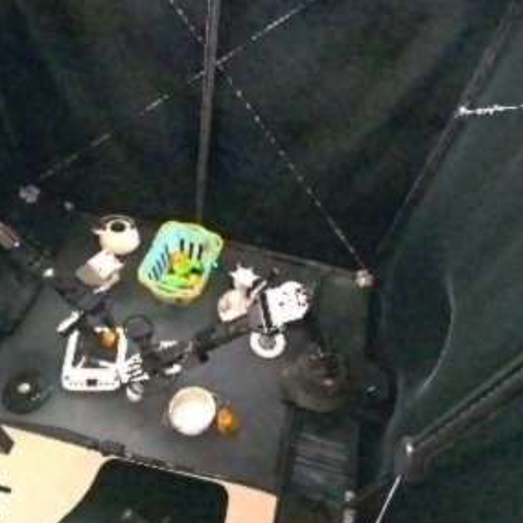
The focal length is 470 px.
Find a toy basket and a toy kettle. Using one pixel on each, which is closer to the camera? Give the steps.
Toy basket: pixel (168, 295), depth ≈ 130.6 cm
Toy kettle: pixel (124, 242), depth ≈ 148.9 cm
Compare the depths: 130.6 < 148.9
Closer to the camera: toy basket
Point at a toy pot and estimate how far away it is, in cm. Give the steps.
Pixel: (194, 406)
Opposite edges: (180, 432), (202, 388)
Size in the image = √((202 - 180)² + (432 - 388)²) = 49 px
Real size ≈ 12.3 cm
Distance from the camera = focal length × real size / size in the image = 470 × 12.3 / 49 = 118.0 cm
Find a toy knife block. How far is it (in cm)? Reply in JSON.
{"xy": [102, 264], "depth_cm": 134.1}
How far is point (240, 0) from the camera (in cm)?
101.2
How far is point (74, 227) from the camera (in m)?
1.559
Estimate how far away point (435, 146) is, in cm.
117.6
